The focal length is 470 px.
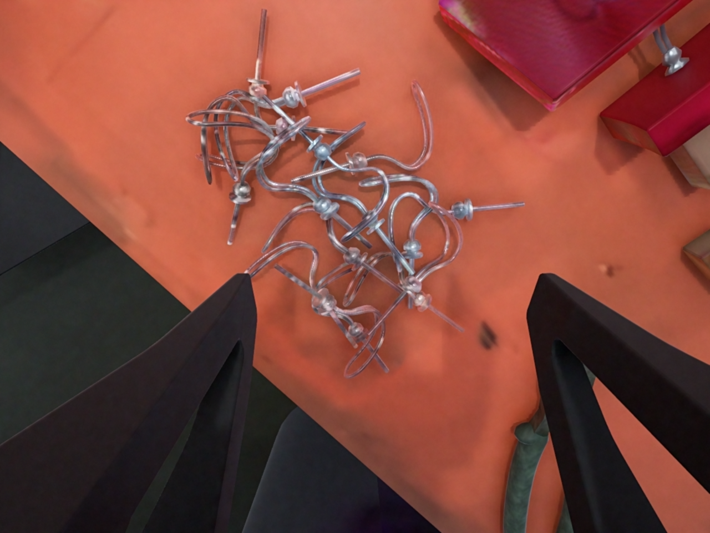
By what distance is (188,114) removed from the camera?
15.9cm

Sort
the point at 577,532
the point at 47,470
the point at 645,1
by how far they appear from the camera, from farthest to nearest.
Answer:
1. the point at 645,1
2. the point at 577,532
3. the point at 47,470

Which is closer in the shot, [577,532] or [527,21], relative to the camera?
[577,532]

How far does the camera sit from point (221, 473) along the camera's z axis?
3.43 inches

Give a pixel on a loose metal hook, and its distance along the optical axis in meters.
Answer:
(288, 95), 0.167 meters

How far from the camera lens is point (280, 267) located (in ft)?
0.596

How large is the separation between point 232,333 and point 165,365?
0.023 m

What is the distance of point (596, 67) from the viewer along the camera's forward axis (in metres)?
0.145

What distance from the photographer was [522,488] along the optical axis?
0.250 meters

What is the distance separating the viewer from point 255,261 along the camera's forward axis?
195 mm

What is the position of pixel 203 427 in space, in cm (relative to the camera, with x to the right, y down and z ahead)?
(-3.0, 3.1, 9.1)

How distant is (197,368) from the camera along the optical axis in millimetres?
72

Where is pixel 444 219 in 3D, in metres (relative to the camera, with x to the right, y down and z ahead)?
(0.037, -0.019, 0.192)

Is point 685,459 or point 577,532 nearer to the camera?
point 685,459

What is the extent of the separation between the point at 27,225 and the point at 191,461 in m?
0.783

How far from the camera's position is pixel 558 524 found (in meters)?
0.276

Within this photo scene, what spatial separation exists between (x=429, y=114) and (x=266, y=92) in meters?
0.061

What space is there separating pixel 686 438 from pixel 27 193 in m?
0.830
